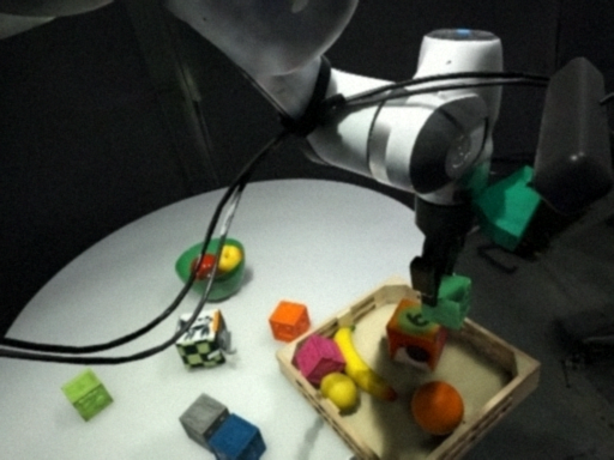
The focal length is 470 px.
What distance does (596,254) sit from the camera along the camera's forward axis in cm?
198.4

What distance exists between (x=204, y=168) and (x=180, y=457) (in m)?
1.012

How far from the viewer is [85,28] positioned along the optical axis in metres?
1.267

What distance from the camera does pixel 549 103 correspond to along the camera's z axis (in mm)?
315

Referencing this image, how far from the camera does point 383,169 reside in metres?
0.435

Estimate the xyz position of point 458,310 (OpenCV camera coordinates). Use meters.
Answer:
(0.204, 0.109, 0.630)

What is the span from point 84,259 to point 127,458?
0.680 meters

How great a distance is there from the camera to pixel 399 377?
76.2 cm

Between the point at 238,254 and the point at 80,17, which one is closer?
the point at 238,254

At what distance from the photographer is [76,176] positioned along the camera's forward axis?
1.426 m

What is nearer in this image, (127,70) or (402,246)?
(402,246)

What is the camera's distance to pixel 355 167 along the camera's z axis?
46.4 cm

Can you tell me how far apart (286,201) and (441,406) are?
31.56 inches

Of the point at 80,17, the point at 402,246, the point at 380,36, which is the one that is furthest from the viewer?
the point at 380,36

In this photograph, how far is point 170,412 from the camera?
79.3cm

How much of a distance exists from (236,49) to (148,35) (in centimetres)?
121.5

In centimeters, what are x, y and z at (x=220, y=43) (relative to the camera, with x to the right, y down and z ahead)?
(-4.8, -10.4, 26.0)
